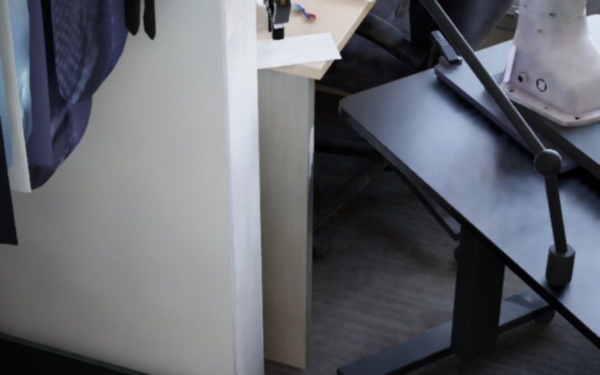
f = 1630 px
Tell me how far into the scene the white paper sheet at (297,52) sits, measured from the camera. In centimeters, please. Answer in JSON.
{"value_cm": 292}
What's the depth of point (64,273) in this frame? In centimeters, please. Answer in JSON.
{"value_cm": 310}
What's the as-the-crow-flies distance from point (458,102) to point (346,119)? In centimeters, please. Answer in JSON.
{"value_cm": 20}
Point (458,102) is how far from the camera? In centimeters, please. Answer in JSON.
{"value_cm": 283}
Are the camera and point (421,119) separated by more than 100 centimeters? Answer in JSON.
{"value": true}
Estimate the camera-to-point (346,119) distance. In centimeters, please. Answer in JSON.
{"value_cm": 281}
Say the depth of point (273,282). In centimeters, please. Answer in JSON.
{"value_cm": 325}
